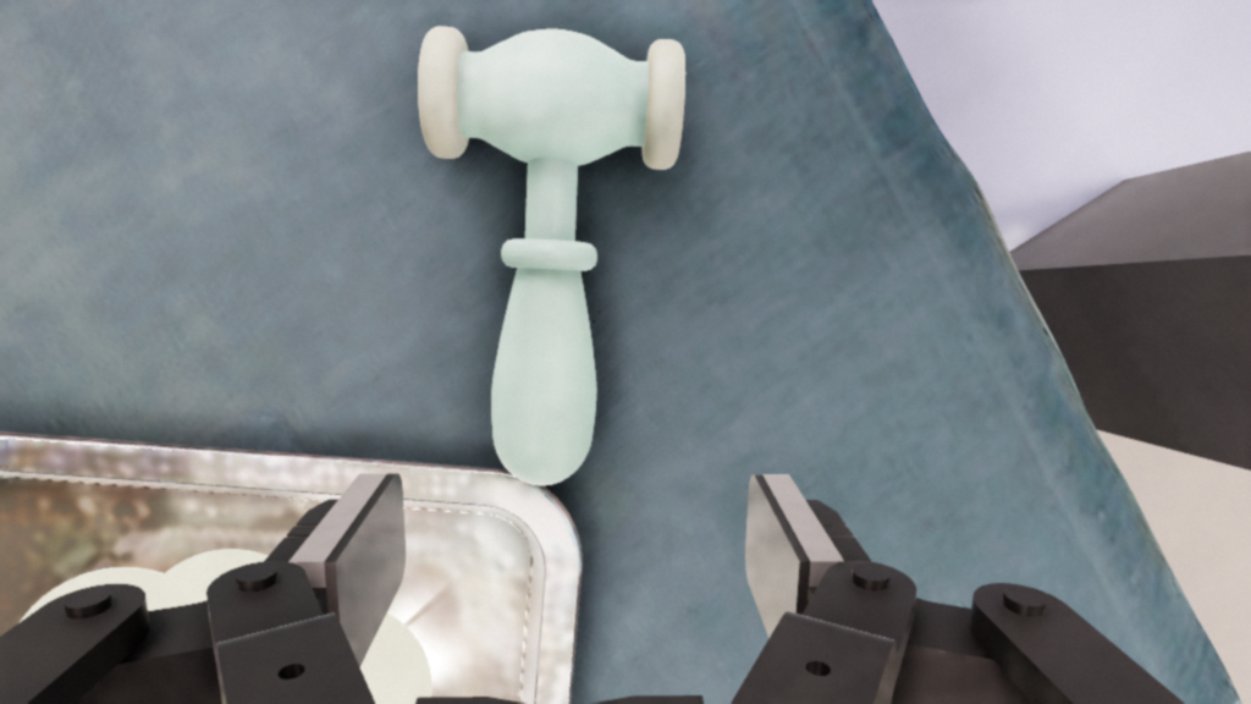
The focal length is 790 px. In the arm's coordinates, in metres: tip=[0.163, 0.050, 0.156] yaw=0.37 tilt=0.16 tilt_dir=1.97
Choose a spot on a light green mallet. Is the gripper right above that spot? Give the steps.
Light green mallet: at (555, 130)
Going straight down, the gripper lands at: (584, 451)
Error right in the image ≈ -0.009 m
Error up in the image ≈ 0.086 m
Image right, in the arm's axes = (cos(yaw), sin(yaw)) = (cos(0.37), sin(0.37)) = (0.932, 0.362)
Image up, in the arm's axes = (-sin(yaw), cos(yaw)) = (-0.362, 0.932)
Move = error right * image right + error up * image up = -0.009 * (0.932, 0.362) + 0.086 * (-0.362, 0.932) = (-0.040, 0.077) m
Goal = tip + move = (0.163, 0.050) + (-0.040, 0.077) = (0.123, 0.127) m
Distance to move = sqrt((-0.040)^2 + 0.077^2) = 0.087 m
Lined up (within 0.02 m)? 0.087 >= 0.02, so no
